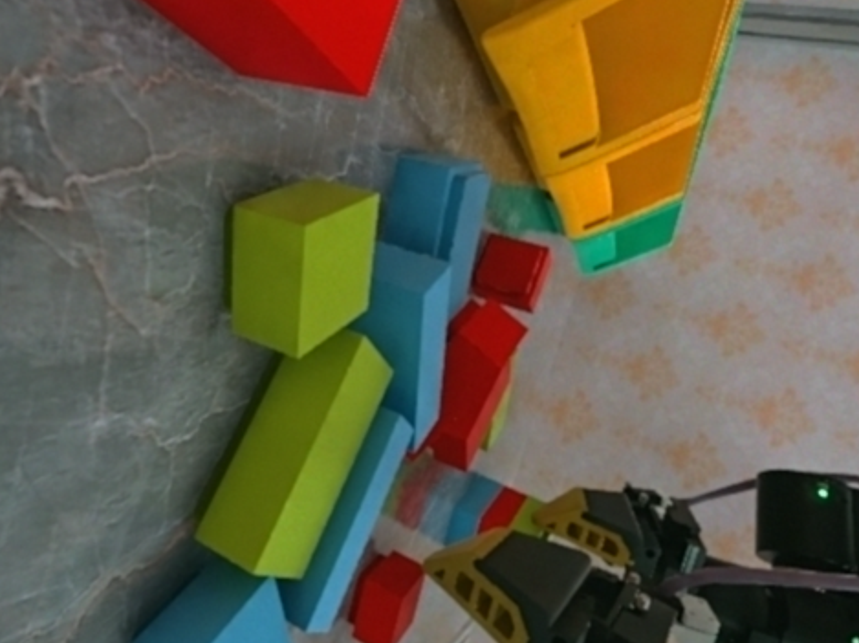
A grasp on the small green toy brick at (303, 292) requires a jaw opening of about 4cm.
Given the small red toy brick at (383, 583) and the small green toy brick at (303, 292), the farther one from the lens is the small red toy brick.
In the real scene, the small red toy brick at (383, 583) and the small green toy brick at (303, 292) are separated by 21cm, point to point.
